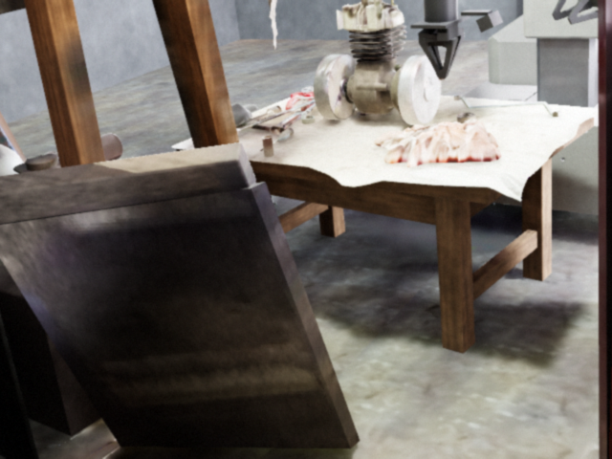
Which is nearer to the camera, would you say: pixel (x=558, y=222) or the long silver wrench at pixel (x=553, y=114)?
long silver wrench at pixel (x=553, y=114)
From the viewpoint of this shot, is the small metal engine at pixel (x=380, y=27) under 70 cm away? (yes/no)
no
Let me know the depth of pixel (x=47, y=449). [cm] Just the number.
135
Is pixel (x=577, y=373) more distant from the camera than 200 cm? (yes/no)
no
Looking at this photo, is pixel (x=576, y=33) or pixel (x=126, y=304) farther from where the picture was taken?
pixel (x=576, y=33)
